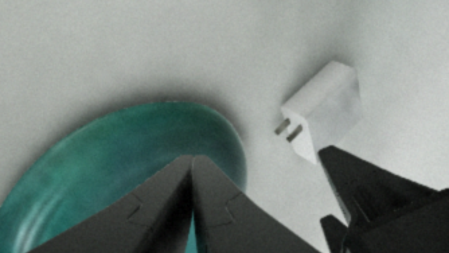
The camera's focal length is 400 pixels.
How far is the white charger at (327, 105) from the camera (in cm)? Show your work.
Real span: about 7.4 cm
Edges: (291, 142), (357, 76)
Apparent span = sqrt((357 - 291)^2 + (142 - 76)^2) = 93 px
Depth = focal length * real span / apparent span = 400 * 7.4 / 93 = 31.8 cm
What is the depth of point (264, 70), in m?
0.282
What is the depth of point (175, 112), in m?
0.229
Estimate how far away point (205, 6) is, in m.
0.230
